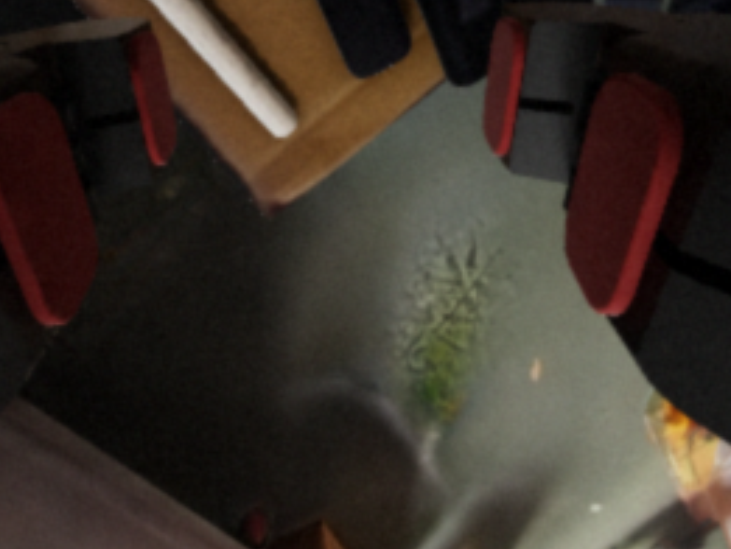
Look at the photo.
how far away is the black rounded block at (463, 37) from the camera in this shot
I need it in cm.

roughly 25.6 cm

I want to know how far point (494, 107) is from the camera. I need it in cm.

roughly 14.3 cm

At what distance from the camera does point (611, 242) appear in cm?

roughly 7.7 cm

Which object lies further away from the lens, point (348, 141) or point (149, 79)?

point (348, 141)

